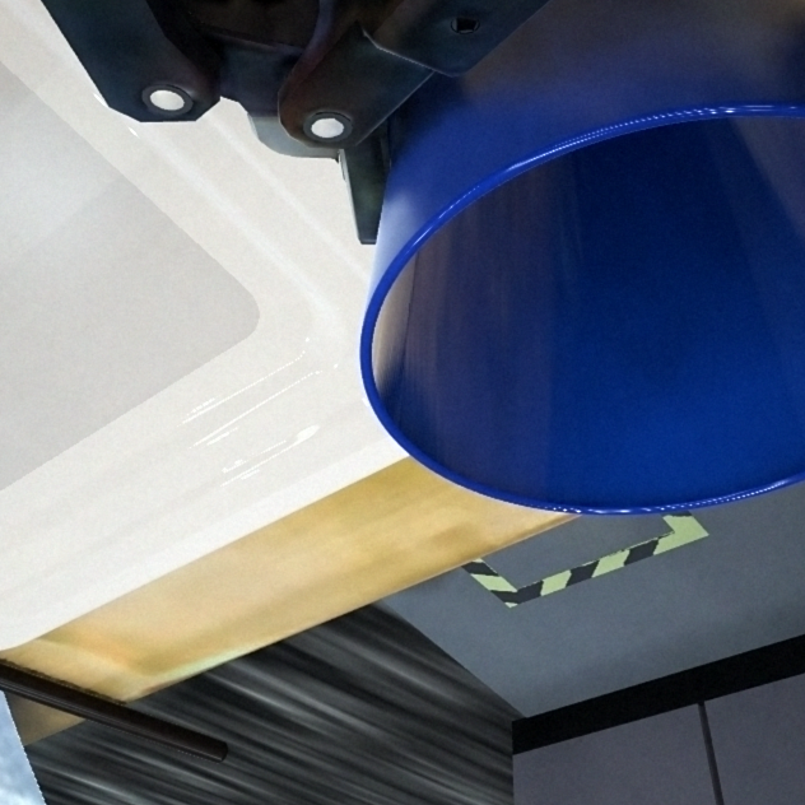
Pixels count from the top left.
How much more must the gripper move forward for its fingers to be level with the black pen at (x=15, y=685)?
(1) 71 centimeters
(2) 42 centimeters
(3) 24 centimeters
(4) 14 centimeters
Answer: 3
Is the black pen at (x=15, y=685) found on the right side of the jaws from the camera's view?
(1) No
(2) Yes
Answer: 1
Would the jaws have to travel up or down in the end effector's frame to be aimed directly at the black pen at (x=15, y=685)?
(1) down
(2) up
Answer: 1
